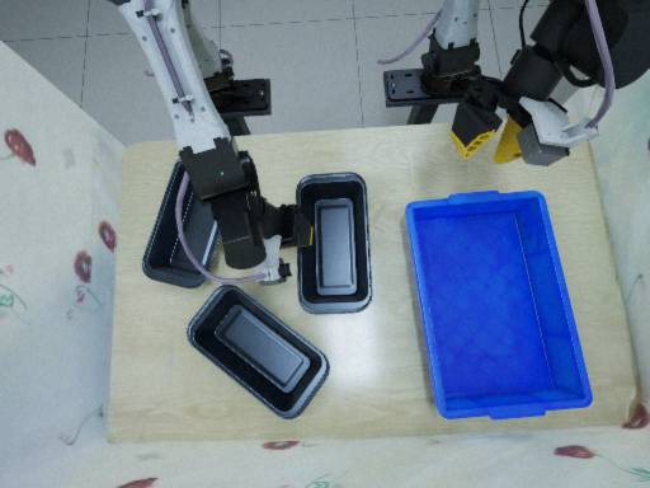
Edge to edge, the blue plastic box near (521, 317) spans 10.0 inches.
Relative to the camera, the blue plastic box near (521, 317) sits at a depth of 29.5 inches.
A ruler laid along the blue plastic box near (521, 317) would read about 15.0 inches.
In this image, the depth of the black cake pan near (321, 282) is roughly 29.4 inches.
